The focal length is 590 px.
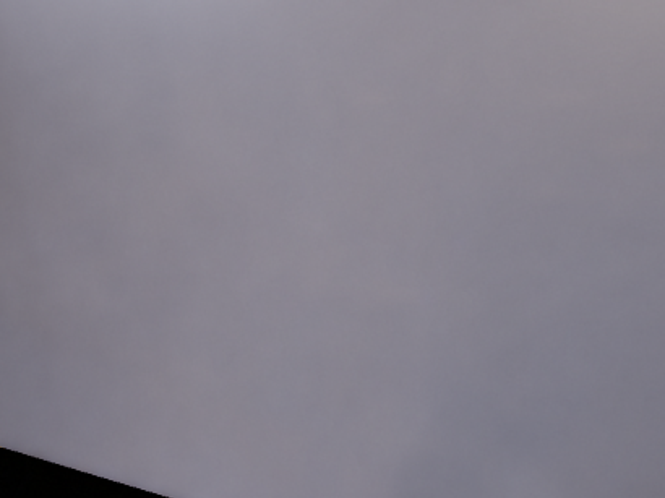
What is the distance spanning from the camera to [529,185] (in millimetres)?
61

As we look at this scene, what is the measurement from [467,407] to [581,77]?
4.0 centimetres

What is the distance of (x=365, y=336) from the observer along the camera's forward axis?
0.074 meters

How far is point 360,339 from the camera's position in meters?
0.074

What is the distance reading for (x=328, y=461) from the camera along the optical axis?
83mm

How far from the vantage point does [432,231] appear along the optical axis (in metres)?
0.066

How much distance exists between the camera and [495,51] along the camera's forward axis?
0.191 ft

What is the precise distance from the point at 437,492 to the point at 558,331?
2.8cm

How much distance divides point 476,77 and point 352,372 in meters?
0.039

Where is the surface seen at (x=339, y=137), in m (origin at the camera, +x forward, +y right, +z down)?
(0.067, 0.001, -0.013)

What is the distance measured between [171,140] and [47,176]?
0.073 ft

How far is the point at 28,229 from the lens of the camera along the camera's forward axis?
90 millimetres

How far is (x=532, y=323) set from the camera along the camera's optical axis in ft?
0.215

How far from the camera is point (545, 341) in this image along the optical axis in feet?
0.215

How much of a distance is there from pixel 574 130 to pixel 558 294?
0.69 inches

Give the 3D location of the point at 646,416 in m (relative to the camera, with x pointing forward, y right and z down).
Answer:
(0.064, 0.035, 0.018)

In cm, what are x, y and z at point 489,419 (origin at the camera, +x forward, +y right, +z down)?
(7.1, 1.9, 2.1)
